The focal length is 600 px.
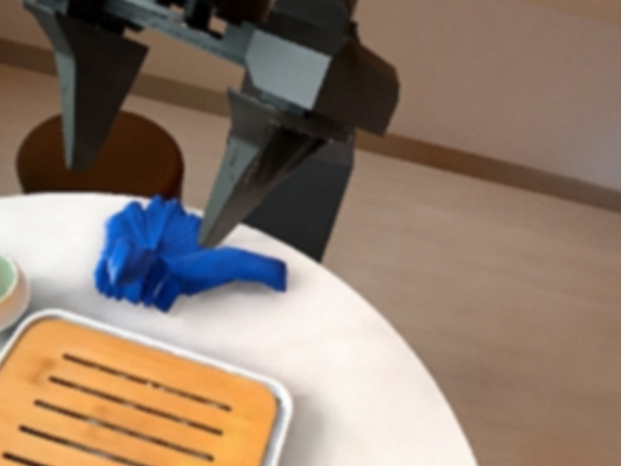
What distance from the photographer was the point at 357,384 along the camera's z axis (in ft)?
1.56

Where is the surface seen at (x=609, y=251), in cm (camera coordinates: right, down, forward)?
(90.5, 6.1, 181.5)

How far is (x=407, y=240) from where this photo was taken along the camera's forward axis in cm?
167.2

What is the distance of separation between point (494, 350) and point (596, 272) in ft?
1.62

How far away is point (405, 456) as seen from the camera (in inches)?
17.33

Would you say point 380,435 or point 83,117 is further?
point 380,435

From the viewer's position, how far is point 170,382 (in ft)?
1.37

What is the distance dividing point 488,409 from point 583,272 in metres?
0.61

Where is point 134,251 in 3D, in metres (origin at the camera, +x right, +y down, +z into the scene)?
(-0.129, 0.015, 0.436)

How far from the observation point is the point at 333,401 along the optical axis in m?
0.46

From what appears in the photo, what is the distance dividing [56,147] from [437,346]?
95.2 centimetres

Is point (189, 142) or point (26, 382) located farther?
point (189, 142)

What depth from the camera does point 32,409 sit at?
38.5 centimetres

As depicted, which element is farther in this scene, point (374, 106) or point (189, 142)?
point (189, 142)

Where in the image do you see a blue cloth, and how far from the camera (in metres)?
(168,242), 0.511 metres

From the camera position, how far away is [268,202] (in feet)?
2.33

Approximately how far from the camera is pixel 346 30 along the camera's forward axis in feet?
1.90

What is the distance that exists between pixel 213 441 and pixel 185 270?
0.16 m
